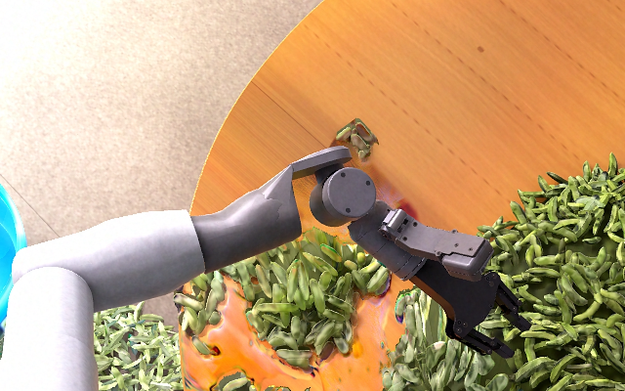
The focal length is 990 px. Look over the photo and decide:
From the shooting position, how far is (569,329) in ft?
4.245

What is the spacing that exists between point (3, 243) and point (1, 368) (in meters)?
1.318

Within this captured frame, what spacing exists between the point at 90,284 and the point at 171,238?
95mm

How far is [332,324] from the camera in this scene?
52.54 inches

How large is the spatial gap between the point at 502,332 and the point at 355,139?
1.145 ft

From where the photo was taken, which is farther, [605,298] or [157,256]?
[605,298]

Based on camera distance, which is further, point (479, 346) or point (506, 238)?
point (506, 238)

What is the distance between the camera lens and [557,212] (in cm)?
140.5

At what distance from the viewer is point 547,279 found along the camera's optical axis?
1354 millimetres

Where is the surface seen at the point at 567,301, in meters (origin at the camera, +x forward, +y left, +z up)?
(1.317, -0.340, -0.141)

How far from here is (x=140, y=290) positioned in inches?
40.93

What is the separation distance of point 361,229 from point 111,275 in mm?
279

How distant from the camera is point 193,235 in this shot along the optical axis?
104.6 cm

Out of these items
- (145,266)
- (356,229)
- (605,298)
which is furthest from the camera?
(605,298)

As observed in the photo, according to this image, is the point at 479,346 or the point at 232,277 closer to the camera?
the point at 479,346

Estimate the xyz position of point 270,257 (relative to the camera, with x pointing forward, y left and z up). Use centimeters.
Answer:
(138.2, 5.9, -8.7)

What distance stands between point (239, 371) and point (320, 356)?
4.34 inches

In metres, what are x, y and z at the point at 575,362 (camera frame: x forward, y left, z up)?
(1.299, -0.345, -0.218)

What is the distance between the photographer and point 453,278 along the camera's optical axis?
3.711 feet

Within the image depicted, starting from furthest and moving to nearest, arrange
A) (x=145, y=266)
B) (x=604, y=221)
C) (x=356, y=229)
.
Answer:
(x=604, y=221), (x=356, y=229), (x=145, y=266)

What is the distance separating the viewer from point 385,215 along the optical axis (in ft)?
3.640

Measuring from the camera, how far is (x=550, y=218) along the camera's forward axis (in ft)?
4.596

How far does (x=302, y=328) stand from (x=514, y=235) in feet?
1.073
